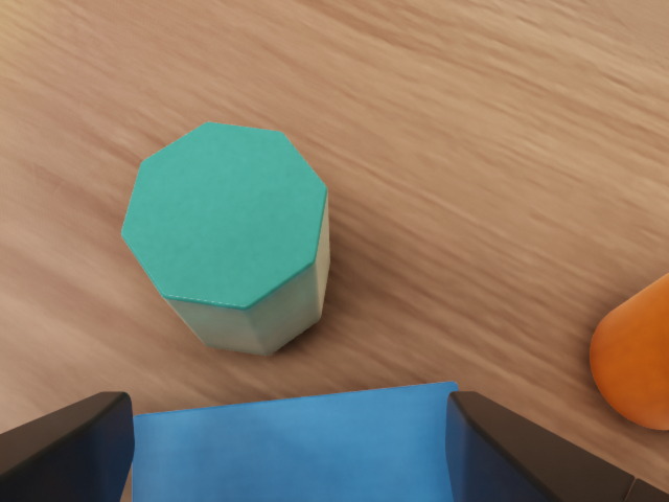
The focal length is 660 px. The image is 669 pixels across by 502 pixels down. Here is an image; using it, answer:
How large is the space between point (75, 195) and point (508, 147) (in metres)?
0.110

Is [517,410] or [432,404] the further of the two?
[517,410]

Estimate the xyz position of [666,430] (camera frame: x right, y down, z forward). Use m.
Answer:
(0.072, 0.039, 0.145)

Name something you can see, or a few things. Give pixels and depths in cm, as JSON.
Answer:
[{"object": "green block", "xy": [255, 273], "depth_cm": 11.4}]

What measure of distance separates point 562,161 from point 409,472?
0.302ft

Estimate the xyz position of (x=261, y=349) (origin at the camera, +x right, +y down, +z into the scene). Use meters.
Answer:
(-0.016, 0.021, 0.143)

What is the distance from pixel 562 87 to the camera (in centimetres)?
17.5

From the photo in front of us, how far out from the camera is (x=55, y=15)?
184 millimetres

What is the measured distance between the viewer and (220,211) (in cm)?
11.8

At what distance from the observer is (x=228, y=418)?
0.388ft

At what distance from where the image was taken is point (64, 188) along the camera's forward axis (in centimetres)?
16.6

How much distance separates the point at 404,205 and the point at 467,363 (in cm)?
4.1

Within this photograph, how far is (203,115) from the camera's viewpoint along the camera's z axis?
0.173 meters

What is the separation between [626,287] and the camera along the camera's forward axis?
0.156m

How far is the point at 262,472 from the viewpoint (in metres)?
0.115

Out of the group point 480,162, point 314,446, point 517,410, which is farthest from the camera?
point 480,162

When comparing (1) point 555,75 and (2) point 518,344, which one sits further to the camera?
(1) point 555,75

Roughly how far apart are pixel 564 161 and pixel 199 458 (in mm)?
113
